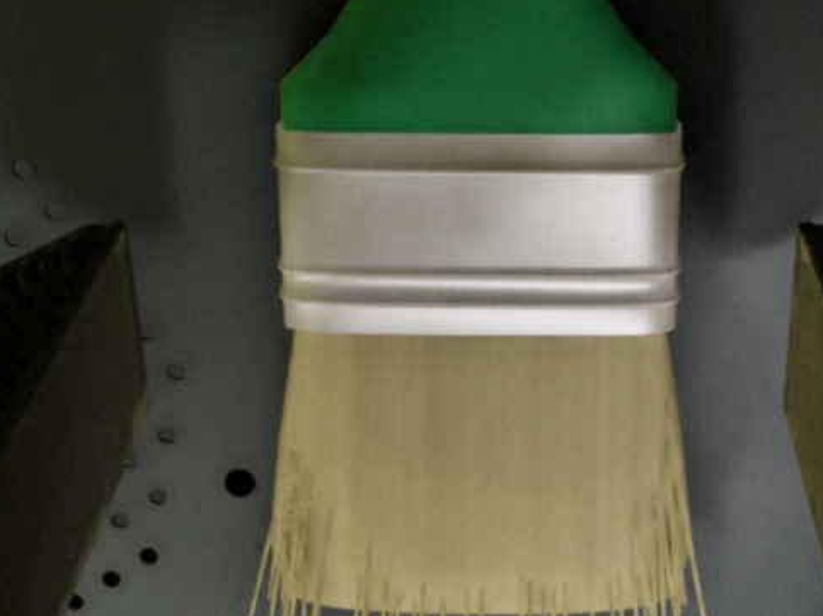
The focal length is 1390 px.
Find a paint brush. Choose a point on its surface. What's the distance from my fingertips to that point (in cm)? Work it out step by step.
Where the fingertips would meet: at (468, 261), depth ~ 17.7 cm
Paint brush: at (460, 329), depth ~ 18.1 cm
Forward = object depth - fingertip depth = 18.1 - 17.7 = 0.4 cm
Right of the fingertips ~ -0.1 cm
Down from the fingertips ~ 0.9 cm
Distance = sqrt(forward**2 + right**2 + down**2) = sqrt(0.4**2 + (-0.1)**2 + 0.9**2) = 1.0 cm
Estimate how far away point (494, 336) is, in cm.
18.2
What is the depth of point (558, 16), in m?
0.172
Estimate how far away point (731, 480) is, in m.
0.201
